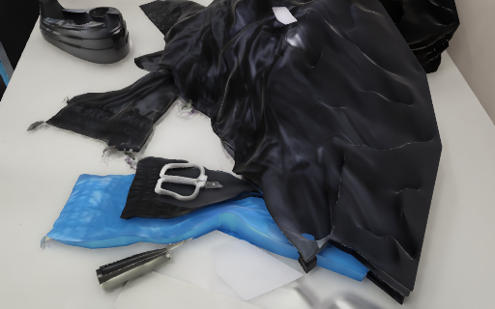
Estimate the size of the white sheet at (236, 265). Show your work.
Real size ≈ 9.0 cm
Edges: (209, 249), (276, 288)
Apparent size = √((276 − 209)² + (288 − 249)²) = 78 px
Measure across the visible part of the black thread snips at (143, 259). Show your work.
Real size ≈ 11.1 cm
Edges: (98, 280), (193, 238)
Apparent size = √((193 − 98)² + (280 − 238)²) = 104 px
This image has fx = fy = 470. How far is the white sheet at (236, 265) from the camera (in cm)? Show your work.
Depth = focal length × real size / apparent size = 470 × 9.0 / 78 = 54.2 cm
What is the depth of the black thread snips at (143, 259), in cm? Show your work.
Depth = focal length × real size / apparent size = 470 × 11.1 / 104 = 50.2 cm
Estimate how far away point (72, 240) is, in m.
0.548
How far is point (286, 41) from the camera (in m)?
0.645
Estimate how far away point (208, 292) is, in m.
0.514
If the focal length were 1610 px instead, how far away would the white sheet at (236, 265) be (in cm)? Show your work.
Depth = focal length × real size / apparent size = 1610 × 9.0 / 78 = 185.8 cm
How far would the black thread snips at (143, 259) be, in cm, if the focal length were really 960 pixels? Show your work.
Depth = focal length × real size / apparent size = 960 × 11.1 / 104 = 102.5 cm
